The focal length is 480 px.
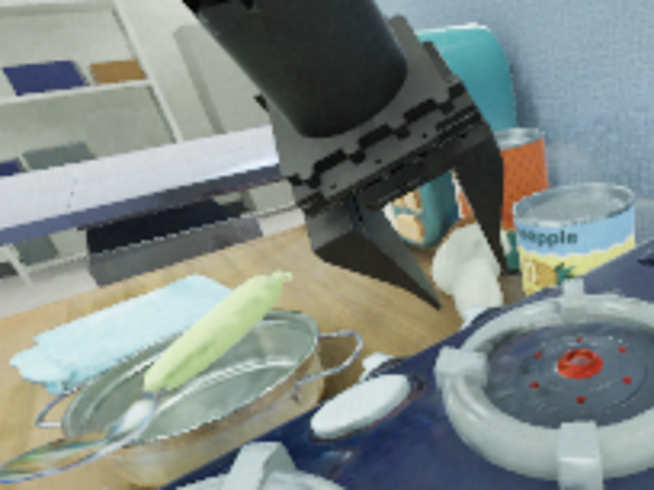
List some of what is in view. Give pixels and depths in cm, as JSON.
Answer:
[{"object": "utensil", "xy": [49, 462], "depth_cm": 20.0}]

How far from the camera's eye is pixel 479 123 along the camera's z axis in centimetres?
19.1

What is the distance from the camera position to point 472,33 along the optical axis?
0.366m

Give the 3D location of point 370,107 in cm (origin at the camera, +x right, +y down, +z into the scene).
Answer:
(2.3, -5.3, 20.3)

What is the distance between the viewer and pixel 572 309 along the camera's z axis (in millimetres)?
144

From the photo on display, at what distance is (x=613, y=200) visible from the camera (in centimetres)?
24.6

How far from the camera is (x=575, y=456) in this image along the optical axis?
86mm

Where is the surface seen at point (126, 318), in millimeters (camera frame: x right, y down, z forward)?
(-118, 56, 416)

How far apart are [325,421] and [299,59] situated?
12.2cm

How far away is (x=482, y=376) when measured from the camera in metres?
0.131

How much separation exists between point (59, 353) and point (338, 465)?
11.77 inches

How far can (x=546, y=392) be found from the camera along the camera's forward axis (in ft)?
0.382

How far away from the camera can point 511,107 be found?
37.1cm
